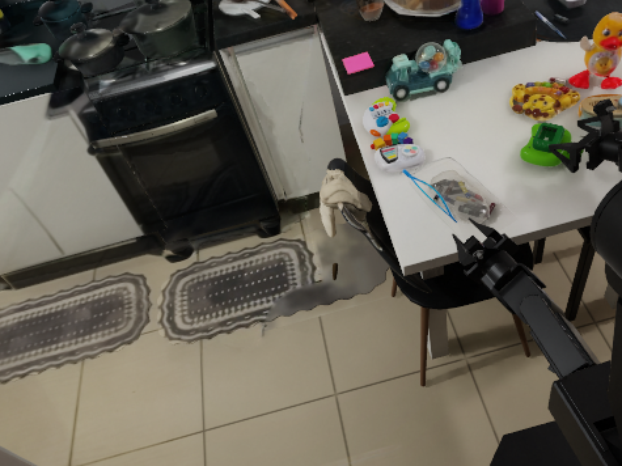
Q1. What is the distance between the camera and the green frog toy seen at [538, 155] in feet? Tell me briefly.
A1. Around 3.9 ft.

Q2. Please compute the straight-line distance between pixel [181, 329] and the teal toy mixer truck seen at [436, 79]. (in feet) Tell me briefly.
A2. Close to 4.4 ft.

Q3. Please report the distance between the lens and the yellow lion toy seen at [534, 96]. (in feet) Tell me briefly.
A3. 4.4 ft or so.

